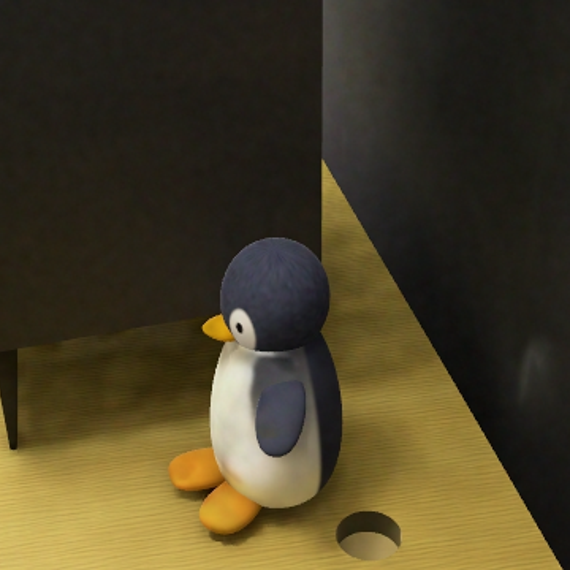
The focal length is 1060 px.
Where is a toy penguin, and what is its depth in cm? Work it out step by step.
Position in the image: (265, 364)
Opposite edges: (236, 531), (305, 247)
Span in pixels = √((305 − 236)² + (531 − 247)²) = 292 px
True span ≈ 24.1 cm
Depth = focal length × true span / span in pixels = 1060 × 24.1 / 292 = 87.5 cm
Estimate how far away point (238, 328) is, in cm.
83.6
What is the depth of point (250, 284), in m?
0.822
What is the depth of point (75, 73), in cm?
79.7
